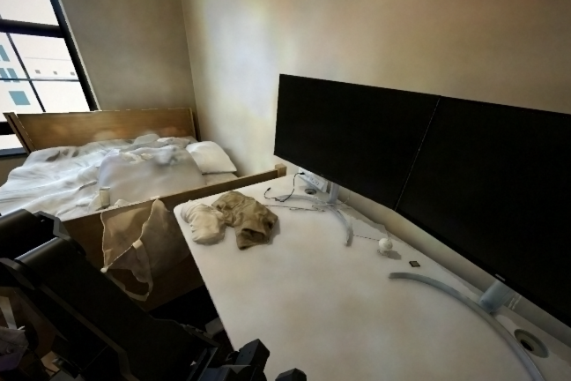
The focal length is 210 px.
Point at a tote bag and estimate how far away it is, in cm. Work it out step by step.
Position in the image: (137, 230)
Edges: (105, 211), (169, 269)
Apparent size = sqrt((169 - 105)^2 + (269 - 211)^2) = 86 px
Physical size ≈ 38.3 cm
Distance from the camera = focal length * physical size / apparent size = 210 * 38.3 / 86 = 93.5 cm
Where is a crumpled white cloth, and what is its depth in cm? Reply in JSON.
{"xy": [212, 230], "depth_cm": 78.7}
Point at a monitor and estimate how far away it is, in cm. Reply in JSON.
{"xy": [518, 227], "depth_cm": 45.7}
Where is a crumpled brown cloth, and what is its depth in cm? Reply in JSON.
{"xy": [250, 212], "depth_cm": 82.2}
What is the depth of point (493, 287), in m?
0.615
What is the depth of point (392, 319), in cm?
59.2
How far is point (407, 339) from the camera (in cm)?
55.2
